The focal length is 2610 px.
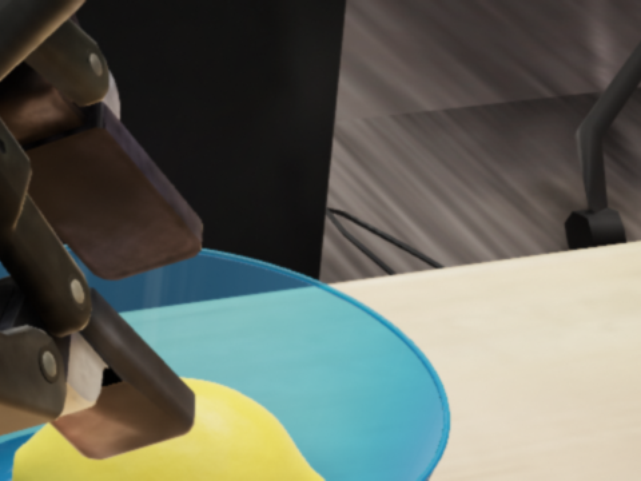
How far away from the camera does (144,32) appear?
236.4cm

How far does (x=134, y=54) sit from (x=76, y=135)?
1.938 metres

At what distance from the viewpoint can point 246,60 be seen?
96.07 inches

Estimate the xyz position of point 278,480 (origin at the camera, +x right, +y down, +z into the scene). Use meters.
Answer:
(-0.009, 0.049, 0.538)

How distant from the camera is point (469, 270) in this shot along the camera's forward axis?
705 mm

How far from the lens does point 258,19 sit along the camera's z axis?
2428mm

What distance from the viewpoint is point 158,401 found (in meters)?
0.431

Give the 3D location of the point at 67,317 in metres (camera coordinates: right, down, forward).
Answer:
(-0.039, 0.012, 0.402)

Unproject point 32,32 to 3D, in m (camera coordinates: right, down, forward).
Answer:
(-0.019, -0.014, 0.176)

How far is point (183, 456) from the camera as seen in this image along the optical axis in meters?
0.530

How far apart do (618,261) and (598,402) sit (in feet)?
0.257

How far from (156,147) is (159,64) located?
0.272ft

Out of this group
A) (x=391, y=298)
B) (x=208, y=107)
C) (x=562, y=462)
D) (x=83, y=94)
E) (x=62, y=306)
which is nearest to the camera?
(x=62, y=306)

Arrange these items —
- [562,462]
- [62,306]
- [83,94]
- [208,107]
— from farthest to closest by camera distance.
[208,107], [562,462], [83,94], [62,306]

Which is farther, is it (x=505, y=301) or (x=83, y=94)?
(x=505, y=301)

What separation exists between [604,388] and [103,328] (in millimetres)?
265

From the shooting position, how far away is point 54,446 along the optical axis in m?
0.538

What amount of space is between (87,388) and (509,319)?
28.5 cm

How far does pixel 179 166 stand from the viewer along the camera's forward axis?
2447mm

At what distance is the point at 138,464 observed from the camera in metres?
0.529

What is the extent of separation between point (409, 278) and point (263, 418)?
6.25 inches

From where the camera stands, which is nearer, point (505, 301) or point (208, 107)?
point (505, 301)
